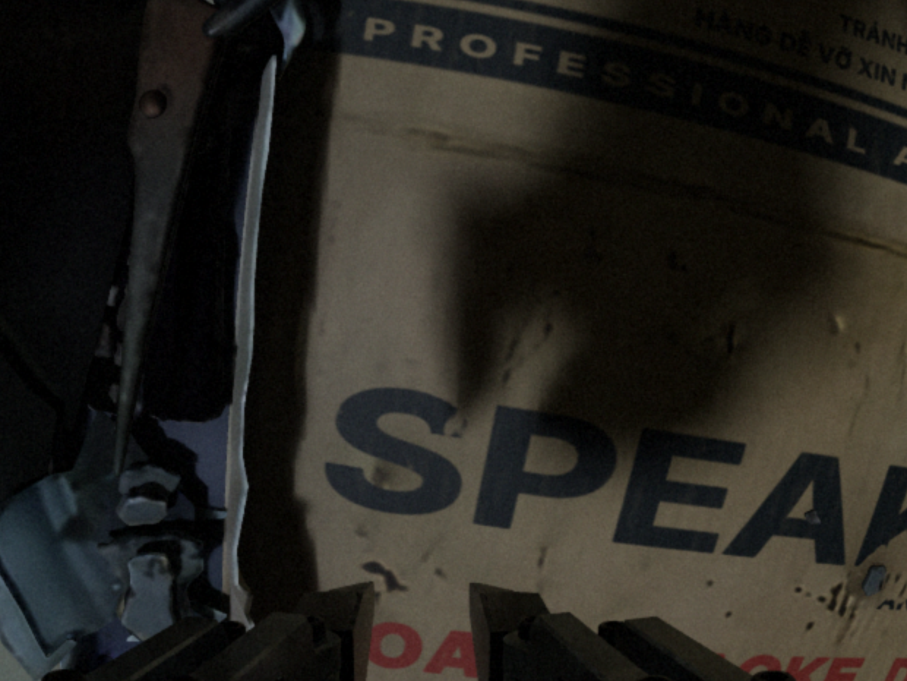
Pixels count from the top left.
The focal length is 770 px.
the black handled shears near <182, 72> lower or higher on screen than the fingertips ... higher
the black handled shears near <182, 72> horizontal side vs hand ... left
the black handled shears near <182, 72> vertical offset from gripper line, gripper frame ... up 14 cm
